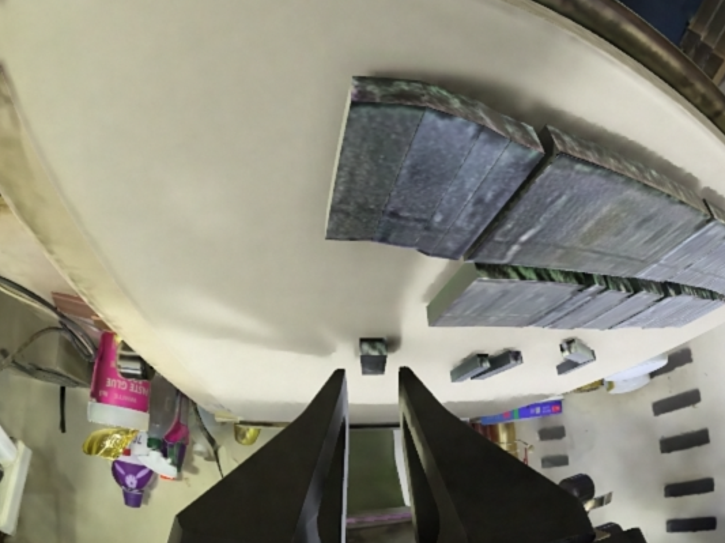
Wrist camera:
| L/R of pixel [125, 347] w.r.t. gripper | left |
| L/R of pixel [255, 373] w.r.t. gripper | left |
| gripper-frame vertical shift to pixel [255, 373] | 15 mm down |
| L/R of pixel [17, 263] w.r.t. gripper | left |
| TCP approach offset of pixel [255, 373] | 22 mm |
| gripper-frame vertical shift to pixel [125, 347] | 63 mm down |
